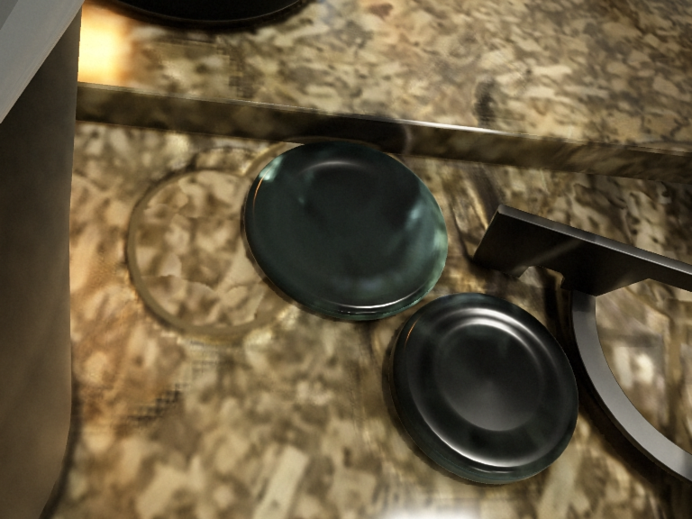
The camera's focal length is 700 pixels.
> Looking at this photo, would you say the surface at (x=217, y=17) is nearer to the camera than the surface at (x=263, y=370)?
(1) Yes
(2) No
2
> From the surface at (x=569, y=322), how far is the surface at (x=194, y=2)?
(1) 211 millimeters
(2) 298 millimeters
1
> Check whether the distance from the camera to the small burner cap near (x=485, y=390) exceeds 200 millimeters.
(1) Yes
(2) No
1
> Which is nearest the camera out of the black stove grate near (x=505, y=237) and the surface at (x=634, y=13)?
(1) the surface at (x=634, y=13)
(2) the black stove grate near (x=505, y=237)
2
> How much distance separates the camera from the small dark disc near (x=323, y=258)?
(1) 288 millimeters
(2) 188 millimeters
1
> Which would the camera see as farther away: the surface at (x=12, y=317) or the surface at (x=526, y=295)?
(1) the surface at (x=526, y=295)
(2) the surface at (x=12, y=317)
1
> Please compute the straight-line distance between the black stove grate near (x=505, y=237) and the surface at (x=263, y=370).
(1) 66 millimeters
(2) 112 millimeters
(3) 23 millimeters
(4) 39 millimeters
2
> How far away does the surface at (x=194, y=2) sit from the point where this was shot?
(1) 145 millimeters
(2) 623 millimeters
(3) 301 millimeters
3
